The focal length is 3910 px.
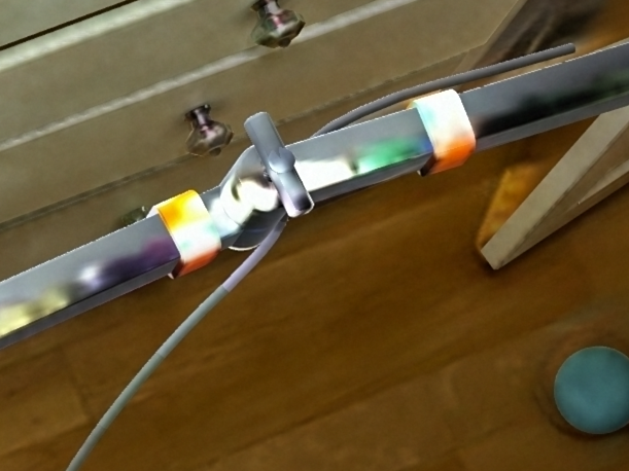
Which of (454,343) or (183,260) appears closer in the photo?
(183,260)

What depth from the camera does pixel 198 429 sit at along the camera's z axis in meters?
2.69

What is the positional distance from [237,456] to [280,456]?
1.20 inches

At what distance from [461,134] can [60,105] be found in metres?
0.75

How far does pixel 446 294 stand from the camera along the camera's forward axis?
276.5 centimetres

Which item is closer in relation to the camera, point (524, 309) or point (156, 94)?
point (156, 94)

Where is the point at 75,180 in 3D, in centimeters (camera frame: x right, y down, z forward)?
(-14.4, -3.3, 236.3)

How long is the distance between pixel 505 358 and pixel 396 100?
1311 mm

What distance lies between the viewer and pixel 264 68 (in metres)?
2.30

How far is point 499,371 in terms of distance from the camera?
108.51 inches

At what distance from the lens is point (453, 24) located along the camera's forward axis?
7.890ft

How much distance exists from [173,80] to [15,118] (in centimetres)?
12.7

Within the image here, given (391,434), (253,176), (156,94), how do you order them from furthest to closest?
(391,434)
(156,94)
(253,176)

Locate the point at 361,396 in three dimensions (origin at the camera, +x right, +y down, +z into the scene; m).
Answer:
(0.033, 0.112, 2.728)

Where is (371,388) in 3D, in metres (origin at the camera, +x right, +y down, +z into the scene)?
(0.039, 0.107, 2.731)

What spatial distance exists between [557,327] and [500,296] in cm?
4.6

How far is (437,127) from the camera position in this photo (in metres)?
1.45

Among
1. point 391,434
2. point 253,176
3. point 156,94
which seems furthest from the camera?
point 391,434

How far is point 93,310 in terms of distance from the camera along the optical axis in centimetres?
270.3

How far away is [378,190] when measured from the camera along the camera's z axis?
2.78 meters

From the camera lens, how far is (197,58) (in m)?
2.21

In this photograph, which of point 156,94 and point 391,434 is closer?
point 156,94

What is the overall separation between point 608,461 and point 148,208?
0.42 meters
